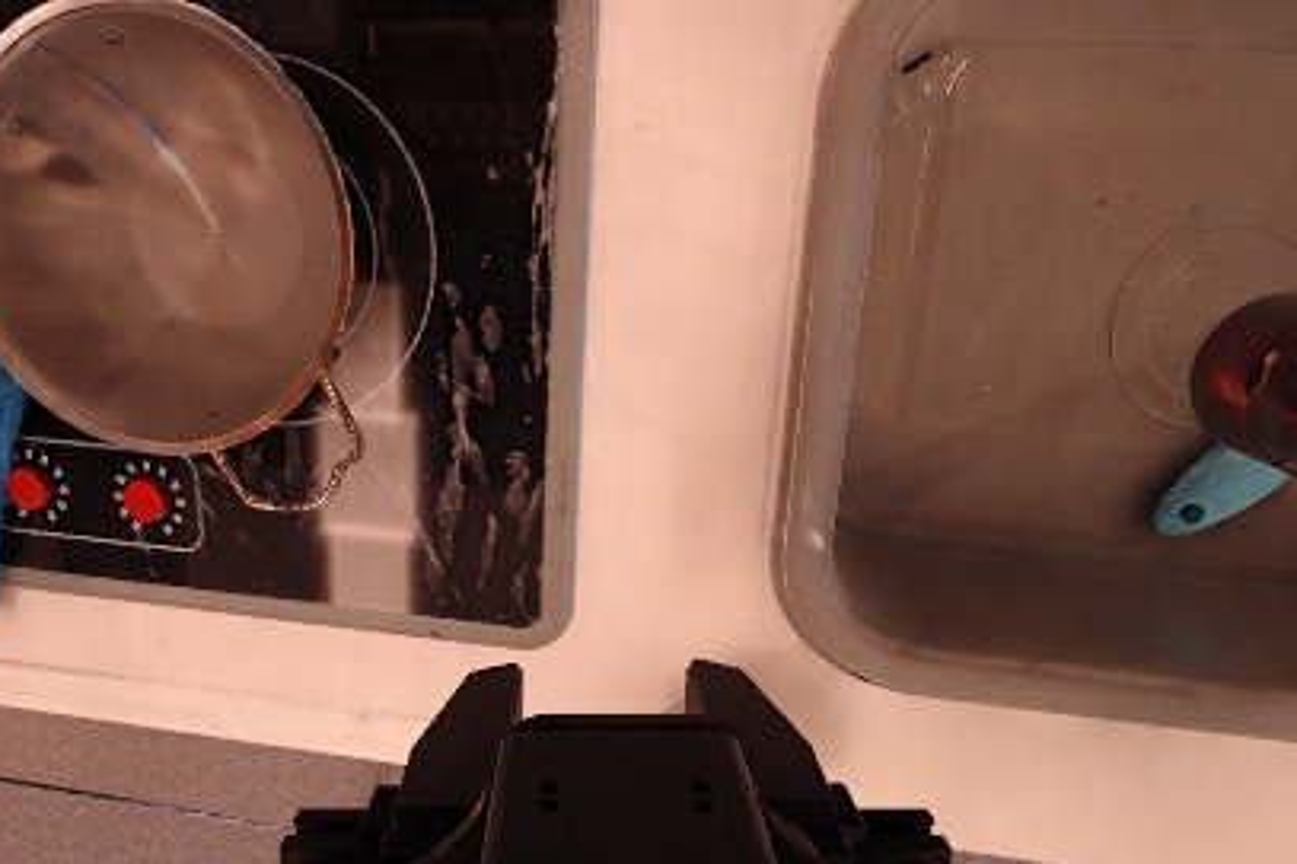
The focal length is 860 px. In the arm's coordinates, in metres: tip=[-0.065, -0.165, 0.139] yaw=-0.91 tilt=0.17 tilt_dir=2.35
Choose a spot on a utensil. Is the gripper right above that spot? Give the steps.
Utensil: pixel (1225, 476)
Where the gripper would land: (636, 593)
Gap right in the picture ≈ 0.163 m
Gap up in the picture ≈ 0.025 m
Picture right, in the arm's axes = (cos(yaw), sin(yaw)) = (cos(-0.91), sin(-0.91)) = (0.614, -0.790)
Picture up, in the arm's axes = (-sin(yaw), cos(yaw)) = (0.790, 0.614)
Move = gap right · picture right + gap up · picture up = 0.163 · (0.614, -0.790) + 0.025 · (0.790, 0.614) = (0.120, -0.113) m
Goal = tip + move = (-0.065, -0.165) + (0.120, -0.113) = (0.055, -0.278) m
Length of the move = √(0.120² + (-0.113)²) = 0.165 m
Lined up (within 0.02 m)? 0.165 ≥ 0.02, so no
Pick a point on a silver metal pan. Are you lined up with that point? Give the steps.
Silver metal pan: pixel (183, 183)
Where the gripper would land: (636, 593)
Gap right in the picture ≈ -0.115 m
Gap up in the picture ≈ 0.105 m
Picture right, in the arm's axes = (cos(yaw), sin(yaw)) = (cos(-0.91), sin(-0.91)) = (0.614, -0.790)
Picture up, in the arm's axes = (-sin(yaw), cos(yaw)) = (0.790, 0.614)
Move = gap right · picture right + gap up · picture up = -0.115 · (0.614, -0.790) + 0.105 · (0.790, 0.614) = (0.012, 0.155) m
Goal = tip + move = (-0.065, -0.165) + (0.012, 0.155) = (-0.053, -0.010) m
Length of the move = √(0.012² + 0.155²) = 0.155 m
Lined up (within 0.02 m)? 0.155 ≥ 0.02, so no
